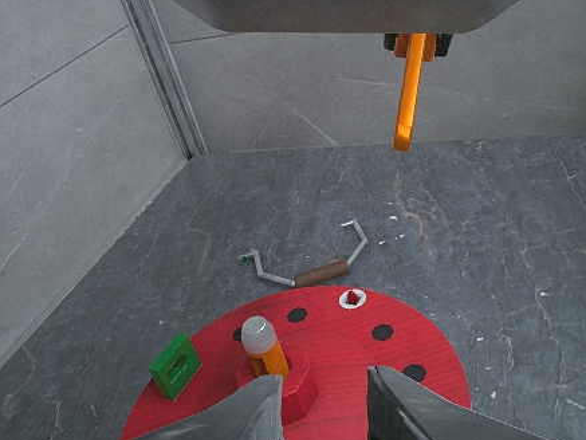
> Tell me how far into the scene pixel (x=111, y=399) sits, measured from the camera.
588 millimetres.
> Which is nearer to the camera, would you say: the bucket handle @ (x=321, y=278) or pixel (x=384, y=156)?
The bucket handle @ (x=321, y=278).
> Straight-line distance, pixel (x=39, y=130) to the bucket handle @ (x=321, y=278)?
416 millimetres.
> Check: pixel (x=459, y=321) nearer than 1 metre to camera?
Yes.
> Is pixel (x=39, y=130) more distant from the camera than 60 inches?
No.
